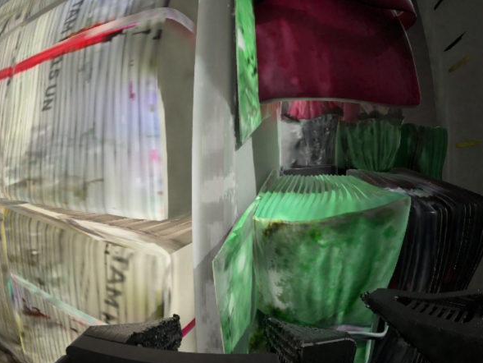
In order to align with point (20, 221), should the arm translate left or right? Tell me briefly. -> To grasp point (20, 221), the jaws have to slide left.
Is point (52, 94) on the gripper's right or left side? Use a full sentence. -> To bring the tool in line with point (52, 94), nudge it left.
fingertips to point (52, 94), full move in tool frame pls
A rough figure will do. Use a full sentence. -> The gripper should go 16 cm left, 17 cm up and 4 cm forward.
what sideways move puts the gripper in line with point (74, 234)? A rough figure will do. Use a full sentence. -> The side-to-side move that centers the gripper on point (74, 234) is 12 cm left.
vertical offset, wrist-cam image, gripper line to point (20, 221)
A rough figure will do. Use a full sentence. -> In the wrist camera image, the vertical offset of point (20, 221) from the gripper's pointing line is 5 cm up.
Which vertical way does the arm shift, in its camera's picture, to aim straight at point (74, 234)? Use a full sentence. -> In the camera picture, the jaws need to travel toward point (74, 234) by going up.
